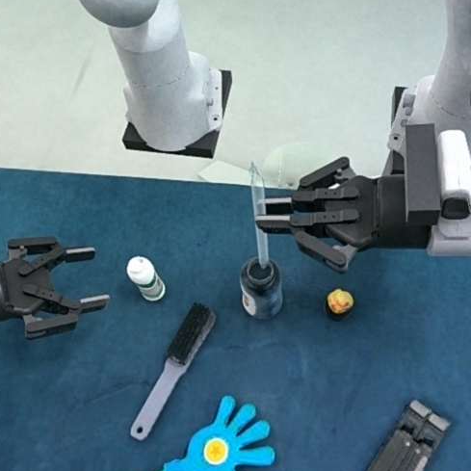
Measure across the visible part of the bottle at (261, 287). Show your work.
Physical span ≈ 5.5 cm
Endpoints: (241, 288), (281, 287)
Apparent span = √((281 − 241)² + (288 − 287)²) = 40 px
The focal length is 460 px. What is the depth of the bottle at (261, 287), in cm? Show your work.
Depth = focal length × physical span / apparent span = 460 × 5.5 / 40 = 63.2 cm
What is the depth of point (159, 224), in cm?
80.1
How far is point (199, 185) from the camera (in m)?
0.837
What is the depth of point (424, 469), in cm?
61.3
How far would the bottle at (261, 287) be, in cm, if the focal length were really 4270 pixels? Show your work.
Depth = focal length × physical span / apparent span = 4270 × 5.5 / 40 = 587.1 cm
